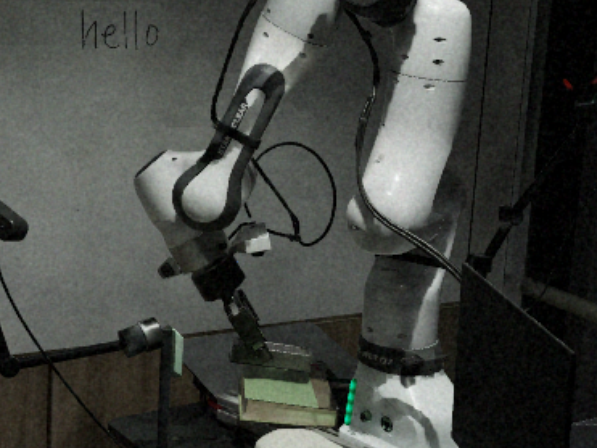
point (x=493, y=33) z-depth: 250cm.
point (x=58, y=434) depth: 221cm.
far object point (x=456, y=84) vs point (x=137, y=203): Point (x=137, y=203).
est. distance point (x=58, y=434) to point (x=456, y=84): 103cm.
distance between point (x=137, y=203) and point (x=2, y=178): 26cm.
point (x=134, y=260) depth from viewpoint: 220cm.
